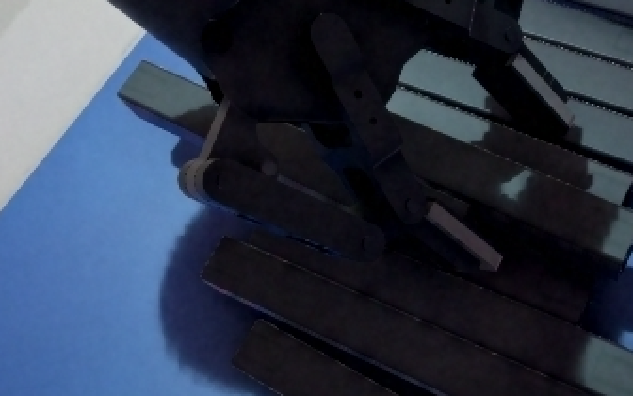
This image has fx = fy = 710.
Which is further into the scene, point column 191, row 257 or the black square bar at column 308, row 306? point column 191, row 257
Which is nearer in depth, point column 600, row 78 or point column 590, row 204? point column 590, row 204
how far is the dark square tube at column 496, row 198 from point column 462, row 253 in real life 3.2 centimeters
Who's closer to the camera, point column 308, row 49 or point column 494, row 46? point column 308, row 49
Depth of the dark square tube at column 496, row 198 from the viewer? 25.6 centimeters
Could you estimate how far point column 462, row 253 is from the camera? 23.6 centimeters
